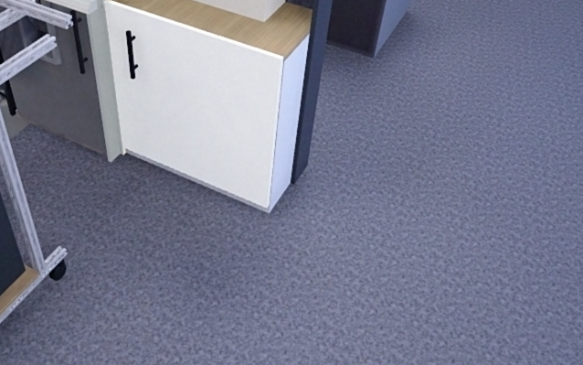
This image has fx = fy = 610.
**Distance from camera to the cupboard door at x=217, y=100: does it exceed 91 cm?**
yes

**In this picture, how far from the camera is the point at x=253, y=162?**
about 149 cm

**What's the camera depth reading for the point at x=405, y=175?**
about 176 cm

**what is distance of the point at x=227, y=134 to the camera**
about 147 cm

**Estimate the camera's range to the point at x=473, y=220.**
about 166 cm

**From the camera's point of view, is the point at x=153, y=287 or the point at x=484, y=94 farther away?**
the point at x=484, y=94

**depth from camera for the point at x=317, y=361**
about 132 cm

